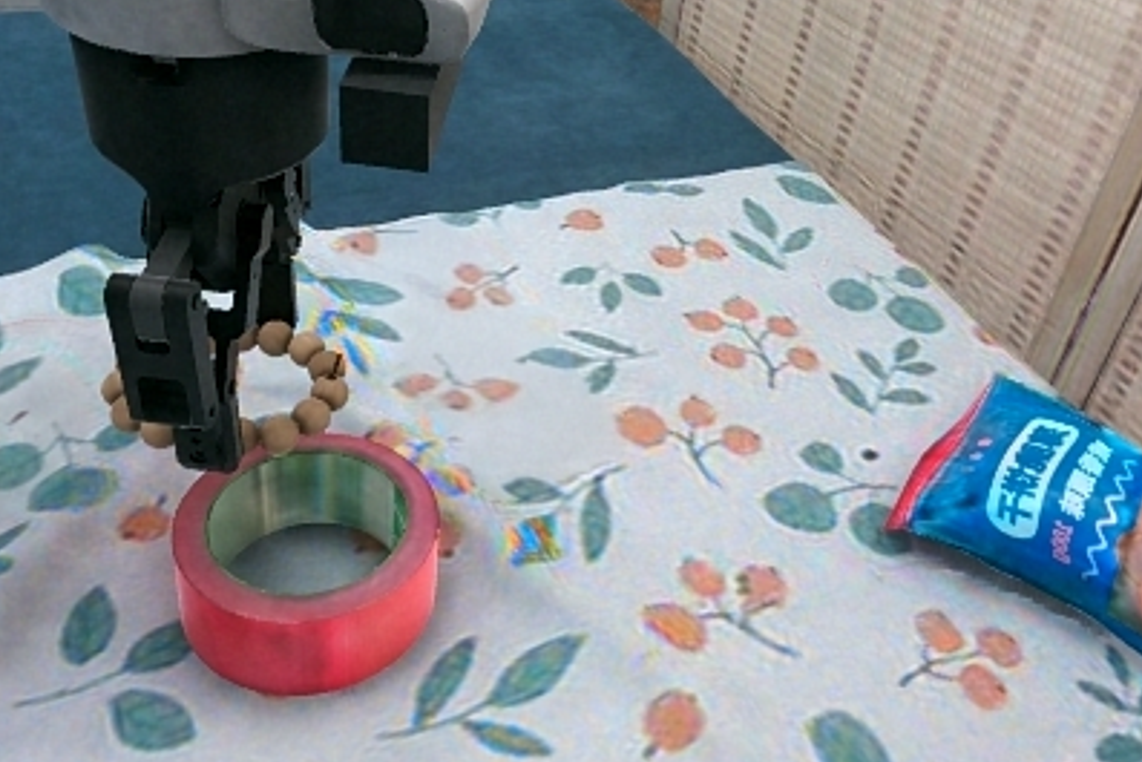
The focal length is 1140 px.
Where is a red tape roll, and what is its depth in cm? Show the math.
Location: (358, 648)
Edge pixels: (173, 563), (437, 563)
Apparent size = 437 - 173 = 264 px
Physical size ≈ 9.8 cm
Distance = focal length · physical size / apparent size = 1140 · 9.8 / 264 = 42.3 cm
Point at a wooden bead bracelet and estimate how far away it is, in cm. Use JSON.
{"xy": [320, 404], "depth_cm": 43.0}
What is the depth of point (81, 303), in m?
0.598
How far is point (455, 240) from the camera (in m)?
0.696
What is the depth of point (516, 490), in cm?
53.6
